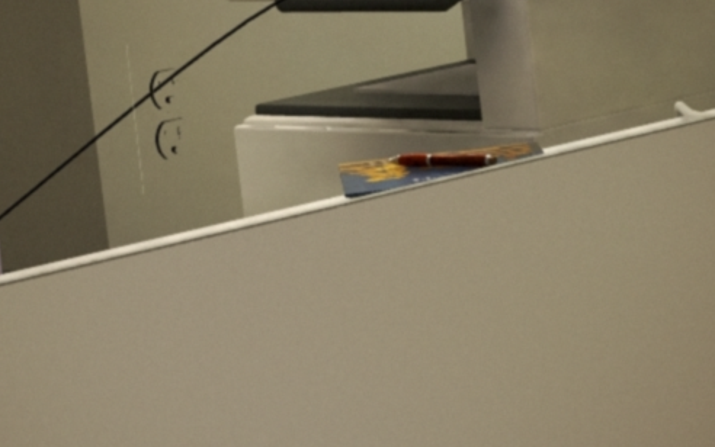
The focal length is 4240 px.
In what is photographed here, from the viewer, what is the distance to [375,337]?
3354mm

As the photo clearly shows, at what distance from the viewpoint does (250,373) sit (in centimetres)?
327.4

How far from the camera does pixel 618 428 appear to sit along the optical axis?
11.580 ft

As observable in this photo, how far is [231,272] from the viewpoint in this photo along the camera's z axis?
10.689ft

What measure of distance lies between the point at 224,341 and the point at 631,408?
0.439 m

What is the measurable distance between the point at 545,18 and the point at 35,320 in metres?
2.284

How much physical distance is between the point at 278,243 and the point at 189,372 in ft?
0.425

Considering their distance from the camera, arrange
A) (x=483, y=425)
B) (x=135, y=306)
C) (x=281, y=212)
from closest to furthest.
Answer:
(x=135, y=306) → (x=483, y=425) → (x=281, y=212)

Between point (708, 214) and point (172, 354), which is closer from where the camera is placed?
point (172, 354)

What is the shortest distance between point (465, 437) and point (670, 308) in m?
0.248

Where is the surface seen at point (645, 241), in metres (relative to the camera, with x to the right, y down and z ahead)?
(0.241, 0.015, 3.542)

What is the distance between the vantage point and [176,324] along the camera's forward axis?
3.225m

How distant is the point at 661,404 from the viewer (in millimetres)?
3561

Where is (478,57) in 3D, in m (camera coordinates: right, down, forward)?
(0.155, -0.212, 5.411)

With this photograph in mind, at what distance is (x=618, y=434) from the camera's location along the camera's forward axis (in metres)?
3.530

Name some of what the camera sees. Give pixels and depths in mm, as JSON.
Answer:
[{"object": "red pen", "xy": [454, 161], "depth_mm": 3896}]

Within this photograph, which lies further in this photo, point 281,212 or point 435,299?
point 281,212

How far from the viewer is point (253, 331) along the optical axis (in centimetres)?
327.4
